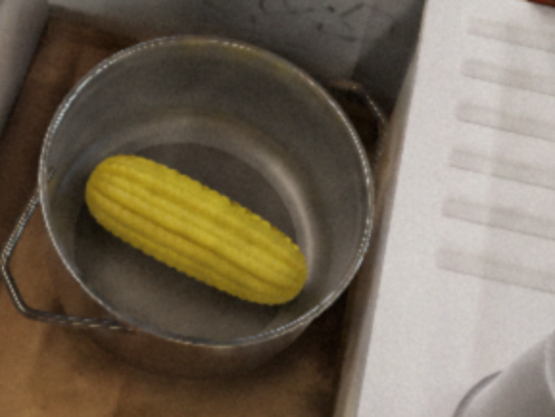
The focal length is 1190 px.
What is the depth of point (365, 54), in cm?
48.5
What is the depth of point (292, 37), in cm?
48.4
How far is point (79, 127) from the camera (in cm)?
45.0
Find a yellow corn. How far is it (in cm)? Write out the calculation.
Pixel: (191, 221)
Edges: (90, 177), (303, 283)
Apparent span = sqrt((303 - 90)^2 + (283 - 177)^2) = 238 px
Physical span: about 9.0 cm
Distance = focal length * physical span / apparent span = 1190 * 9.0 / 238 = 45.0 cm
